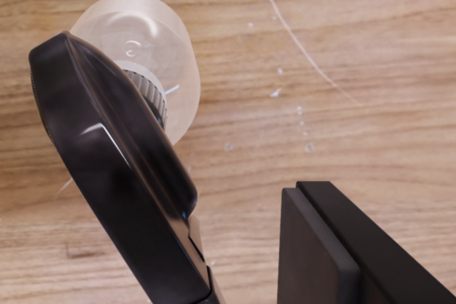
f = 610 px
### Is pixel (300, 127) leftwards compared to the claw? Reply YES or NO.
NO

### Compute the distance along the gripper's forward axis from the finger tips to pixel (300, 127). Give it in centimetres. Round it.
Around 22 cm to go.

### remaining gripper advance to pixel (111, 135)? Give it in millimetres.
34 mm or so.

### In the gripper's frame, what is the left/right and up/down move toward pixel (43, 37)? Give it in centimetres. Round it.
Move the gripper 4 cm to the left and 3 cm up.

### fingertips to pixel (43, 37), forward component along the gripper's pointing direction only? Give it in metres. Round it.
I'd say 0.21 m.

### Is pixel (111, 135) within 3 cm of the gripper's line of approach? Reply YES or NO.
YES

